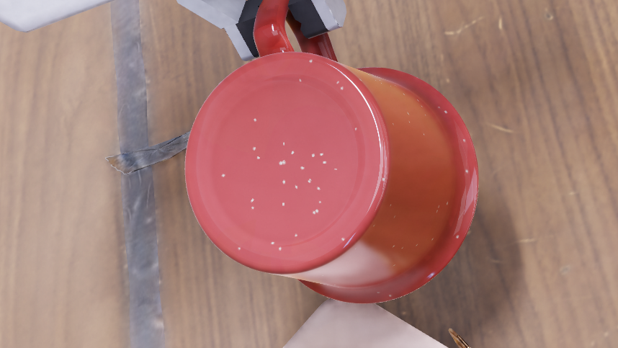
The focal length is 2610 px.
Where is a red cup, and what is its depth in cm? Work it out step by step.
Pixel: (335, 134)
Edges: (213, 89), (452, 257)
Apparent size = sqrt((452 - 213)**2 + (257 - 89)**2) = 292 px
Real size ~ 11.6 cm
Depth = focal length * real size / apparent size = 2610 * 11.6 / 292 = 103.7 cm
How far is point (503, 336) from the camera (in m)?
1.064
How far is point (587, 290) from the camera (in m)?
1.057
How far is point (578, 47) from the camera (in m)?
1.149
